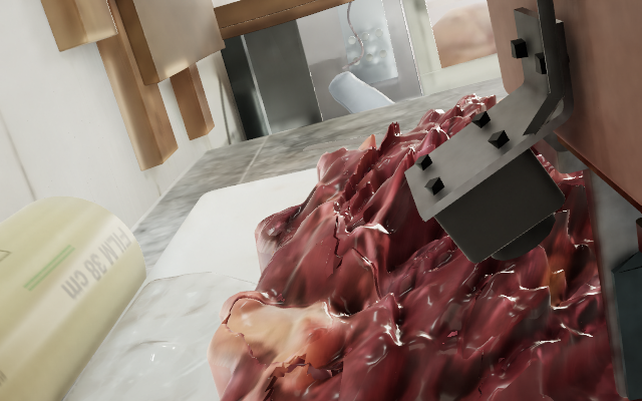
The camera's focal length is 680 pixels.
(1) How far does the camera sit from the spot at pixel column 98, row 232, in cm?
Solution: Approx. 40.2 centimetres
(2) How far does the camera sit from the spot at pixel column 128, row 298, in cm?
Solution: Approx. 40.8 centimetres
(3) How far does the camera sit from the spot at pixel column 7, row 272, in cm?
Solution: Approx. 32.6 centimetres
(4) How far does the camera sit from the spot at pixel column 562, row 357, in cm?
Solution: Approx. 21.6 centimetres
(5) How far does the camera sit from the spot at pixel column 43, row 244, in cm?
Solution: Approx. 36.1 centimetres
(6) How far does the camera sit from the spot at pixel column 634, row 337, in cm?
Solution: Approx. 18.7 centimetres
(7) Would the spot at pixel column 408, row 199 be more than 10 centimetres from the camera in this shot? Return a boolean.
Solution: True
